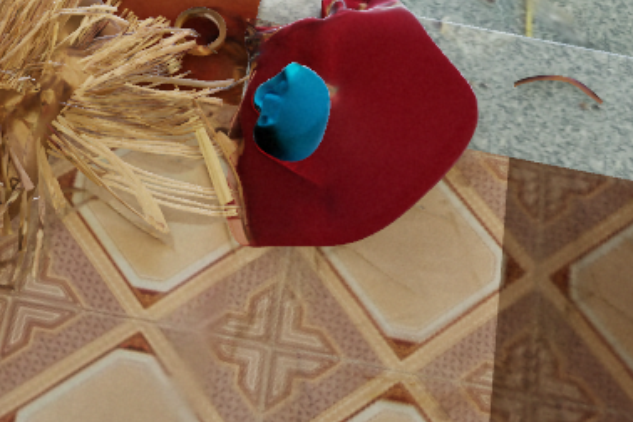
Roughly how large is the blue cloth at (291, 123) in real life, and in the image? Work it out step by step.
Physical size ≈ 16.0 cm
Opposite edges: (291, 64), (291, 162)
Size in pixels = 162 − 64 = 98 px
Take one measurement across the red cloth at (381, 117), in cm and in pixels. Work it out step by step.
Physical size ≈ 40.3 cm
Opposite edges: (232, 117), (478, 117)
Size in pixels = 478 − 232 = 246 px
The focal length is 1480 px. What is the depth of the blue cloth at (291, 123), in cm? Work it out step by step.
Distance = focal length × physical size ÷ size in pixels = 1480 × 16.0 ÷ 98 = 241.6 cm
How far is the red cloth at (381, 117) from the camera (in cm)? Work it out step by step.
Distance = focal length × physical size ÷ size in pixels = 1480 × 40.3 ÷ 246 = 242.5 cm
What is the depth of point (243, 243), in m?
2.346
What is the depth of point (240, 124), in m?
2.442
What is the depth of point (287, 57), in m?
2.468
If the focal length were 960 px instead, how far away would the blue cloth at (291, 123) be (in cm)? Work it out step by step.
Distance = focal length × physical size ÷ size in pixels = 960 × 16.0 ÷ 98 = 156.7 cm
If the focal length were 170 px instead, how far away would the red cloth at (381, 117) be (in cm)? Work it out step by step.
Distance = focal length × physical size ÷ size in pixels = 170 × 40.3 ÷ 246 = 27.8 cm
